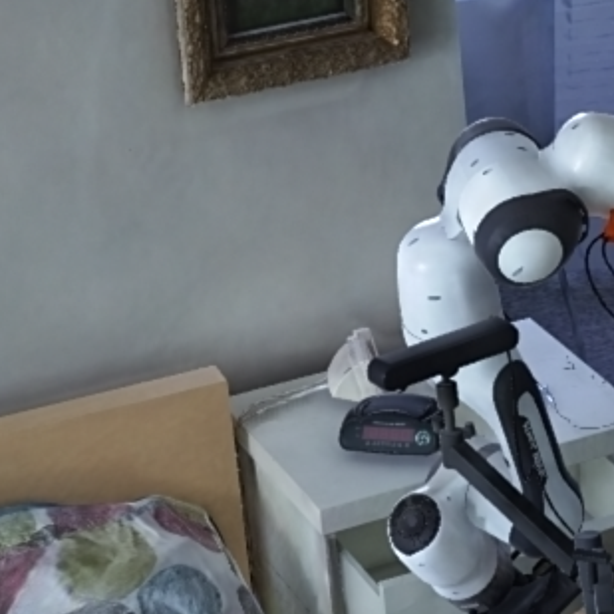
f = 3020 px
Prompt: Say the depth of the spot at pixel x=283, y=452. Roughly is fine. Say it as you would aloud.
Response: three hundred eighty-five centimetres

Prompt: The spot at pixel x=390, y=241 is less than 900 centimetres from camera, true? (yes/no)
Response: yes

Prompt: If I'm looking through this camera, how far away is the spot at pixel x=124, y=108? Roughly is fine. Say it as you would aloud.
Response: three hundred eighty-five centimetres

